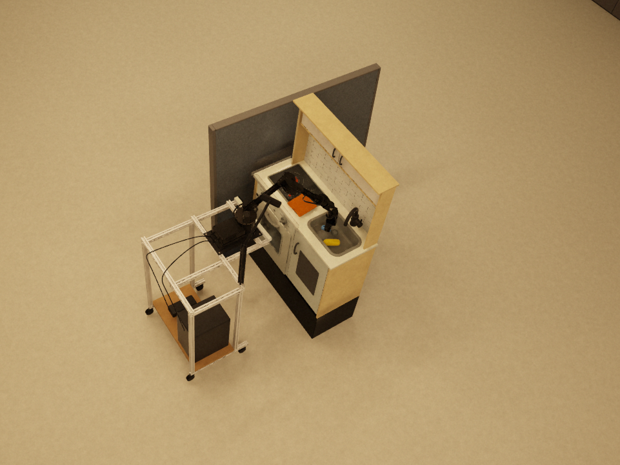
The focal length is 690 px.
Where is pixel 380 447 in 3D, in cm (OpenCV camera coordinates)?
(34.1, 103.2, 334.3)

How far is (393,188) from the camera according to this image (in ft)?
9.55

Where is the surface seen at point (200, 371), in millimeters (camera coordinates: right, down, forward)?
(-544, 692, 3461)

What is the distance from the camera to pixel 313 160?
11.199ft

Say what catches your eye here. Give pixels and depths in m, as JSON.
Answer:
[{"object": "door", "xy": [311, 279], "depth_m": 3.336}]

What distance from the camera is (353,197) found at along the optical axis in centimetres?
323.1

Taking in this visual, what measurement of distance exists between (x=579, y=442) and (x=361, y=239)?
60.01 inches

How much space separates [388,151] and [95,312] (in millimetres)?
2127

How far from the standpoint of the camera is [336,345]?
11.969 ft

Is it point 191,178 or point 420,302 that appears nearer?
point 420,302

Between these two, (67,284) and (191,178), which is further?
(191,178)

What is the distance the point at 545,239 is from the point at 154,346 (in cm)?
242.4

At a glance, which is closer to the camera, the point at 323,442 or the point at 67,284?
the point at 323,442

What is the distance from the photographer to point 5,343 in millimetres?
3417

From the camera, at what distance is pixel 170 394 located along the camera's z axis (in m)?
3.37

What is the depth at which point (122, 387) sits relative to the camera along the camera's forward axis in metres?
3.35

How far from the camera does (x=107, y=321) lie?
11.683 feet

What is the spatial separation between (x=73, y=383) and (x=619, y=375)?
2840mm
